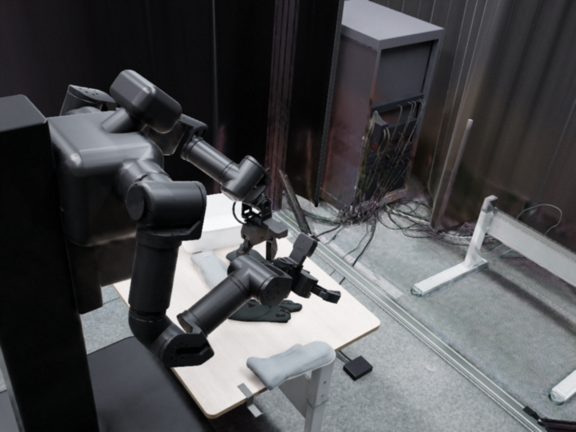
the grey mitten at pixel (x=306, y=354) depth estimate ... 1.54 meters.
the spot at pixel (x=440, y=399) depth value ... 2.28 meters.
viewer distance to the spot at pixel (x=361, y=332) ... 1.68 meters.
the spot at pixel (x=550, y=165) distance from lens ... 2.90 meters.
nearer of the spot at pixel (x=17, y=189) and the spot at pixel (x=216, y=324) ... The spot at pixel (x=17, y=189).
